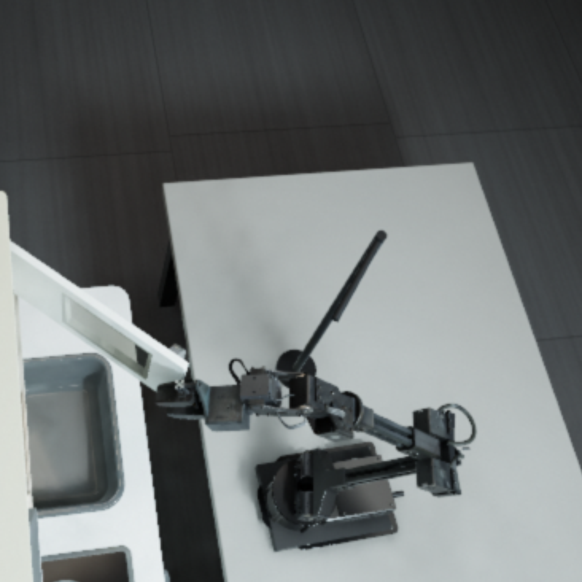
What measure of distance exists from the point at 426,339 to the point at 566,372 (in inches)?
26.97

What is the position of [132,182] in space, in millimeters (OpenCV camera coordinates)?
(-391, -270, 2180)

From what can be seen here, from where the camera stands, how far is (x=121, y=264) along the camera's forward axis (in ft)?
6.817

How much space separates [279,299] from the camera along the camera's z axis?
1636mm

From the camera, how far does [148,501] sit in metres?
1.315

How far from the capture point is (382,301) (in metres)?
1.681

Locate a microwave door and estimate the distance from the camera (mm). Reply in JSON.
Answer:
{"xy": [70, 315], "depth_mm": 1069}

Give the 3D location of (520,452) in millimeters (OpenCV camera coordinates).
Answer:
(386, 273, 1613)

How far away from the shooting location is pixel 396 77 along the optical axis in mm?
2506

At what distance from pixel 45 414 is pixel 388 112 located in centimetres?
141.0

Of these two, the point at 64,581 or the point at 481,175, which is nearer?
the point at 64,581

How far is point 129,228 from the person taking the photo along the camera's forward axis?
2.123m

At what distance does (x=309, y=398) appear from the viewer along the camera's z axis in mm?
993

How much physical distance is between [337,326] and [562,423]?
420 millimetres

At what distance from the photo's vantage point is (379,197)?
5.838 ft

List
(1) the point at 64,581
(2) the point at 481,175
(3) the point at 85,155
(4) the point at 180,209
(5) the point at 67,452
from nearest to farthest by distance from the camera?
1. (1) the point at 64,581
2. (5) the point at 67,452
3. (4) the point at 180,209
4. (3) the point at 85,155
5. (2) the point at 481,175

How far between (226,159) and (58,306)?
1.253 m

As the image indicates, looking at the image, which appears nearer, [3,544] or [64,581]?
[3,544]
